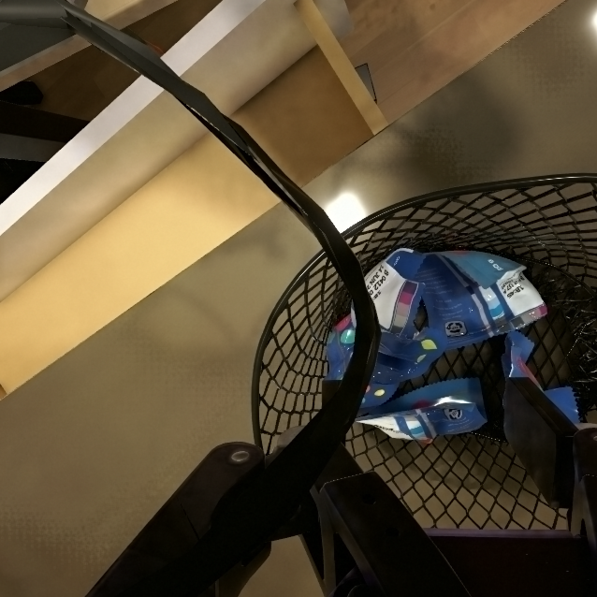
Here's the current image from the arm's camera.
<question>Which one is more in the foreground, the blue sachet at <453, 414> or pixel <120, 267>?</question>
<answer>The blue sachet at <453, 414></answer>
<question>Say the depth of the black mesh bin at <444, 193>.</question>
<answer>16.0 centimeters</answer>
<question>Give the depth of pixel <360, 498> relative to the camera.</question>
<answer>8.7 centimeters</answer>
<question>Which is the closer of the two, pixel <565, 278> or pixel <106, 499>?</question>
<answer>Pixel <565, 278></answer>
<question>Is pixel <225, 47> less than 10 centimeters away from where the picture was taken? True or false?</question>
<answer>False</answer>
<question>Based on this photo, what's the distance between the black mesh bin at <444, 193> and the blue sachet at <453, 414>?</question>
<answer>13.3 centimeters</answer>
